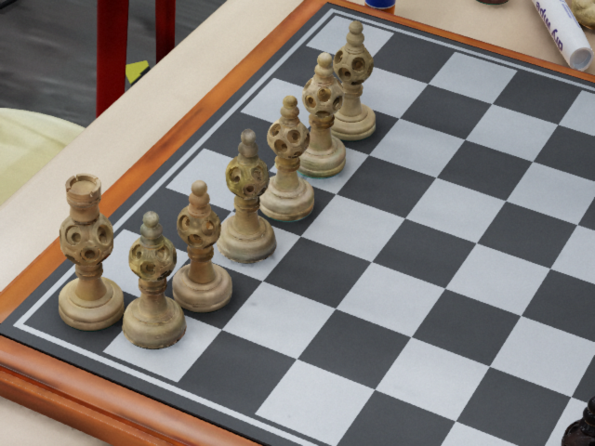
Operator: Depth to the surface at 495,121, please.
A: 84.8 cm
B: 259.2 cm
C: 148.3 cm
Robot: A
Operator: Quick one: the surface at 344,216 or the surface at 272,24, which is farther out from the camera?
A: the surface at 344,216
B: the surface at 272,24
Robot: B
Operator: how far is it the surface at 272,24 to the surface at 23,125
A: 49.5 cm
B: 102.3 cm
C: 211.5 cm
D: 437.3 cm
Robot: A
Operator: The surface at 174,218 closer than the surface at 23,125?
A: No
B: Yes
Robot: B
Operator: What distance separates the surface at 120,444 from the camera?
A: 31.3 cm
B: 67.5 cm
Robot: B
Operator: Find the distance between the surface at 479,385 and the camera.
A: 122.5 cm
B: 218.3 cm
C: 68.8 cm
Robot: C
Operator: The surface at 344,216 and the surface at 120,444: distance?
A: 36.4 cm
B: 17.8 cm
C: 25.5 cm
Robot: B
